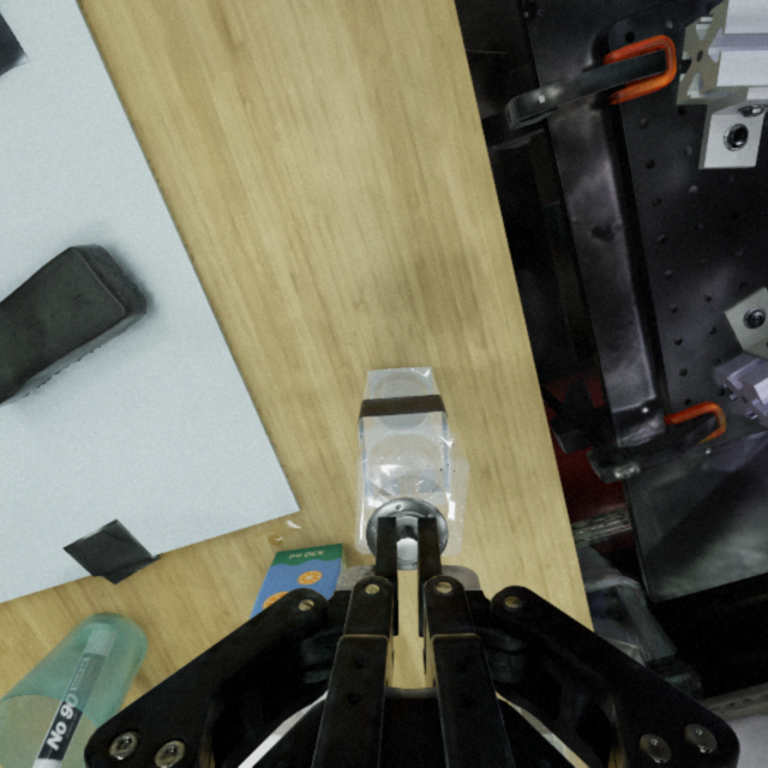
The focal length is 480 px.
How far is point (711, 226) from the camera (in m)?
0.33
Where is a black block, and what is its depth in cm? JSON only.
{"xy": [33, 321], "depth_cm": 28.9}
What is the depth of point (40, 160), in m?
0.29
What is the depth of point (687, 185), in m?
0.32
